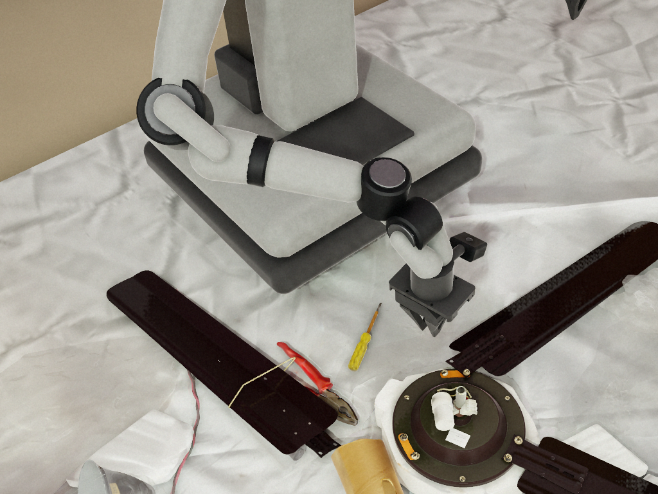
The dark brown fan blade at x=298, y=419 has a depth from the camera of 1.19 m.
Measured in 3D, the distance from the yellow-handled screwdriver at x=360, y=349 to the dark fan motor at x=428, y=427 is 0.22 m.
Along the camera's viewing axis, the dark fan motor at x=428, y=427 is 1.10 m out.
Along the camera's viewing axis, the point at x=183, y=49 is 0.97 m out.
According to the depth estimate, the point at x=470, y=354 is 1.21 m from the camera.
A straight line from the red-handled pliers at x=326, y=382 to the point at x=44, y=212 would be 0.74 m long.
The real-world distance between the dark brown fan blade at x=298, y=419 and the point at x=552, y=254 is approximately 0.57 m.
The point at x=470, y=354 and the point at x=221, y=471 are 0.42 m apart.
